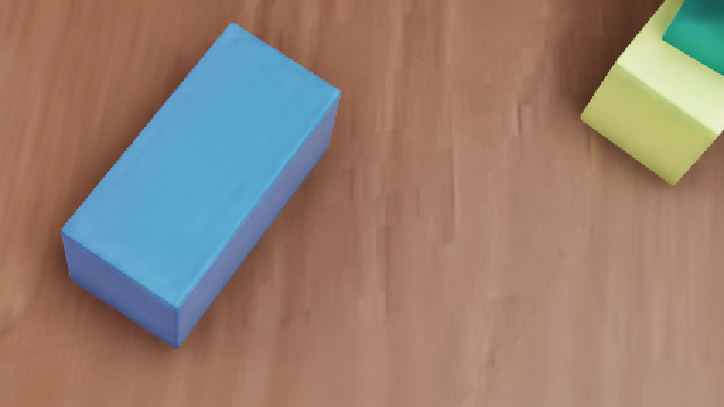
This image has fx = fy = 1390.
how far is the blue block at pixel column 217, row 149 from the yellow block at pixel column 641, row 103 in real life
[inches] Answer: roughly 3.8 inches
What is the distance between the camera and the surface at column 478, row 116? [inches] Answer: roughly 13.0 inches
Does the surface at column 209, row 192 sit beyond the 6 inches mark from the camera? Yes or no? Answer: yes
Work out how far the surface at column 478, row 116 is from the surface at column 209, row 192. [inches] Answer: roughly 3.1 inches
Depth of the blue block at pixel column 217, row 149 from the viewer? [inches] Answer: roughly 11.2 inches
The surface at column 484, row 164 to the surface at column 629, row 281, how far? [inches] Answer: roughly 1.7 inches
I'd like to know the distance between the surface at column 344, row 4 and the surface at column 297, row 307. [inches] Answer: roughly 3.1 inches
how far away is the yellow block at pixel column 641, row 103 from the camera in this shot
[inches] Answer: roughly 12.2 inches
